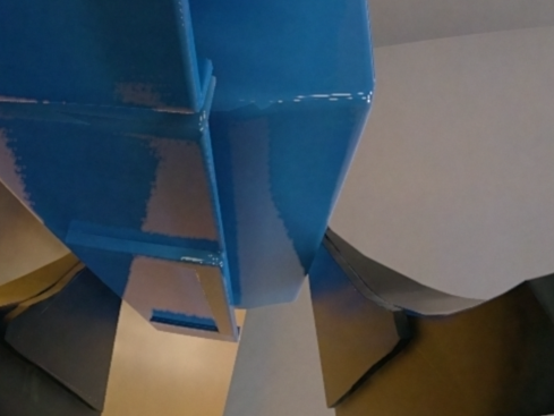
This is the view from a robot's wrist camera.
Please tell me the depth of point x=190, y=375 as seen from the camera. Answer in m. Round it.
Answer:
It's about 0.30 m away.
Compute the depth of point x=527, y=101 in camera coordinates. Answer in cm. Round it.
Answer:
It's 40 cm away.
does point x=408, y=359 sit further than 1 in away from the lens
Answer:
Yes.
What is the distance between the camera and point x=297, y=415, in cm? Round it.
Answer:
Its depth is about 35 cm.
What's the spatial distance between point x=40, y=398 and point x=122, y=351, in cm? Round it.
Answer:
Around 18 cm.
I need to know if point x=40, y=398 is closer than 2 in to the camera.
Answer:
No.
